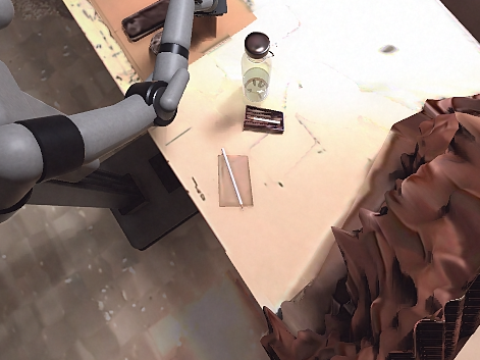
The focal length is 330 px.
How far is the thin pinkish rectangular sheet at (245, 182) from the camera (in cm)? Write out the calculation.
Real span: about 14.3 cm
Endpoints: (236, 155), (253, 205)
Apparent span = sqrt((253 - 236)^2 + (205 - 155)^2) = 53 px
Depth = focal length * real span / apparent span = 330 * 14.3 / 53 = 89.0 cm
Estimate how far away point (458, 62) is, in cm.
92.9
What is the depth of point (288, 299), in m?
0.828
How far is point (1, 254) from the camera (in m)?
1.771
